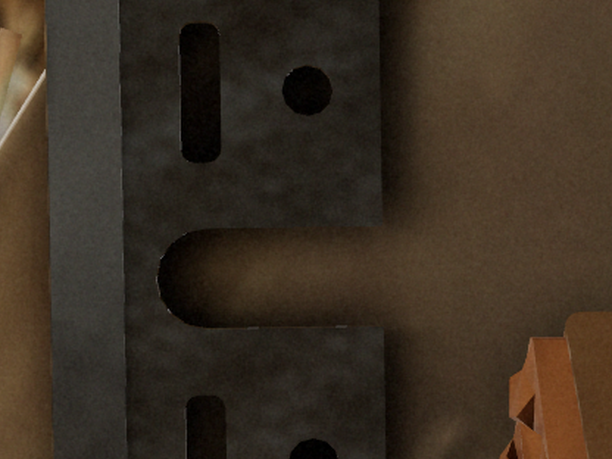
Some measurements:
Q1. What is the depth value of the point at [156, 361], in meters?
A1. 0.132 meters

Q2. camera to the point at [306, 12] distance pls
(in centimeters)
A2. 13.2 centimeters

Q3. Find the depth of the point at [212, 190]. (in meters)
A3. 0.132 meters

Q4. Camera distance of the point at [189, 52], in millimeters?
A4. 135 millimeters

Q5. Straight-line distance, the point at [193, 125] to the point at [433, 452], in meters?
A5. 0.031 meters

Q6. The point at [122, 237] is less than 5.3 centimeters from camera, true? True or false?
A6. false

